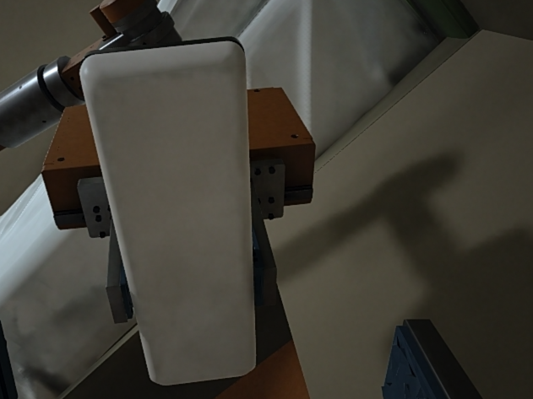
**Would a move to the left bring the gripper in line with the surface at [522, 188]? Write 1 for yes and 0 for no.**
0

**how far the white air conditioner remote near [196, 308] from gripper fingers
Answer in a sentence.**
The distance from the fingertips to the white air conditioner remote near [196, 308] is 94 millimetres.

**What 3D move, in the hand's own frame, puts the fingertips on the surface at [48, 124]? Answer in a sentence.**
In gripper coordinates, the offset from the fingertips to the surface at [48, 124] is 163 millimetres to the left, 66 millimetres down and 380 millimetres forward.

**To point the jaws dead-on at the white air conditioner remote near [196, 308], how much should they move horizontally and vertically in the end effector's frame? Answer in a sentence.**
To line the gripper up with the white air conditioner remote near [196, 308] in its own frame, it should move 2 millimetres to the left and 52 millimetres down.

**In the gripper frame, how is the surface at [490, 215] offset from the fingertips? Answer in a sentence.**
In the end effector's own frame, reaching the surface at [490, 215] takes a move of 238 millimetres to the right, 106 millimetres down and 259 millimetres forward.

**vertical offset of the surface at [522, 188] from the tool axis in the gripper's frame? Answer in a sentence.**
In the gripper's frame, the vertical correction needed to align with the surface at [522, 188] is 83 millimetres down.

